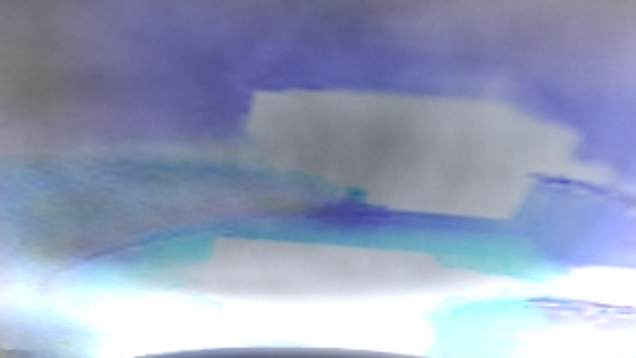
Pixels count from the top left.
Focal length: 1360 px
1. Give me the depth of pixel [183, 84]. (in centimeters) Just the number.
13.4
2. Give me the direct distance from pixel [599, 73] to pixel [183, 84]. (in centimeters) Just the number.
4.0
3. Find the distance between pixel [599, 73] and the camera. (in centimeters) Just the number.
13.2
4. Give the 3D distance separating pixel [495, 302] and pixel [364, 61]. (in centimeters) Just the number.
6.3
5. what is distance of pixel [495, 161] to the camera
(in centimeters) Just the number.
14.8
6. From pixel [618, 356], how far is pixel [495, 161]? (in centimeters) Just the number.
6.6
